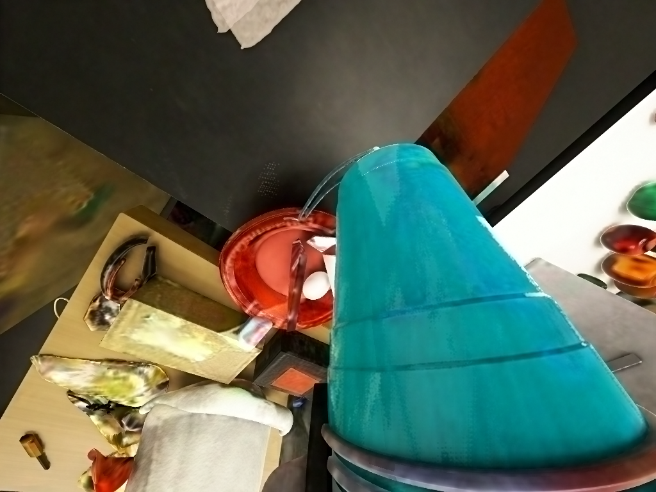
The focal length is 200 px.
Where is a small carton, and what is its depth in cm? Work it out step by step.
Pixel: (211, 342)
Edge pixels: (172, 367), (201, 294)
Size in pixels = √((201 − 172)² + (367 − 294)²) = 79 px
Actual size ≈ 10.0 cm
Distance from the camera = focal length × actual size / size in pixels = 200 × 10.0 / 79 = 25.3 cm
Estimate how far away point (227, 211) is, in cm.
24.8
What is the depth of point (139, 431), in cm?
37.7
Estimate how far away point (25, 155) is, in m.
0.29
